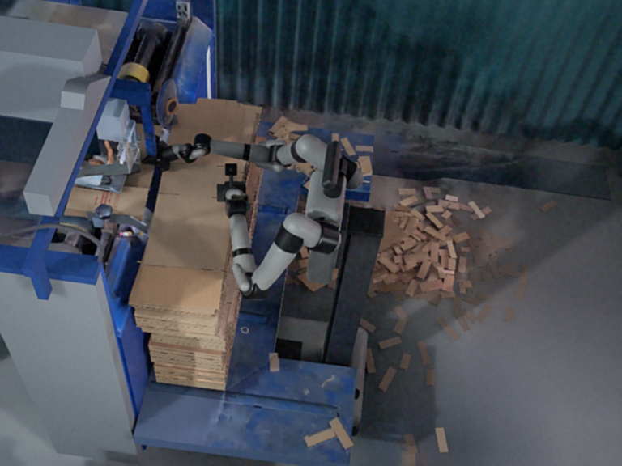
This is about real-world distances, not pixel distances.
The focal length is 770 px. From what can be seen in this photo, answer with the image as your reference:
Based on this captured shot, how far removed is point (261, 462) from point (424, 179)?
1.864 metres

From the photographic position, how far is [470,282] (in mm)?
3891

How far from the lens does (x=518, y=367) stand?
3.641 metres

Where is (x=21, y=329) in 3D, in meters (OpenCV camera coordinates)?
(-0.900, 0.301, 2.389)

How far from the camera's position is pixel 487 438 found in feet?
11.188

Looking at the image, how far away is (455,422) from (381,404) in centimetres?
34.1

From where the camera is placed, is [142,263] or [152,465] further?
[152,465]

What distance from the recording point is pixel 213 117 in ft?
9.982

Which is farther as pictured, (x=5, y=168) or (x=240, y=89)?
(x=240, y=89)

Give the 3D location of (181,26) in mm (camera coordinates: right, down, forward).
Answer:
(-571, -914, 3396)

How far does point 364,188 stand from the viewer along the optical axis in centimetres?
376.9

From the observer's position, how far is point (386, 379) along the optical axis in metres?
3.536

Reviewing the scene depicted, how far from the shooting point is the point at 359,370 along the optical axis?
334.7 cm

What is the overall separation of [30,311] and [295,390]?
117.5 cm

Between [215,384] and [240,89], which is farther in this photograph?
[240,89]

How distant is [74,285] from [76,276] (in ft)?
0.161

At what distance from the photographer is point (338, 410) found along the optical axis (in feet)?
9.983
